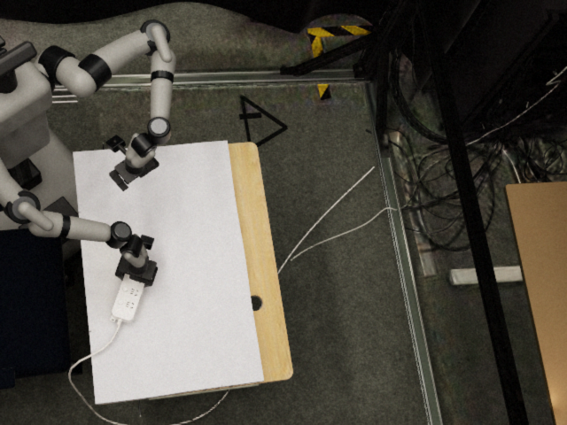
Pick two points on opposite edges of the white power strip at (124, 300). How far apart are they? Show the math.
True span: about 7.0 cm
Edge pixels: (117, 297), (138, 305)
Span in the image = sqrt((138 - 117)^2 + (305 - 297)^2) = 22 px
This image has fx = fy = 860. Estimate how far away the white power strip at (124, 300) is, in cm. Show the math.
Distance from the camera = focal length * true span / span in the image = 860 * 7.0 / 22 = 273.6 cm
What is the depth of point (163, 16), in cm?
376.8
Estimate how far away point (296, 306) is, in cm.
341.3
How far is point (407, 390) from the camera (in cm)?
337.2
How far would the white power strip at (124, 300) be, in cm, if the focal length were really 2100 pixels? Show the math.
Distance from the camera = focal length * true span / span in the image = 2100 * 7.0 / 22 = 668.2 cm
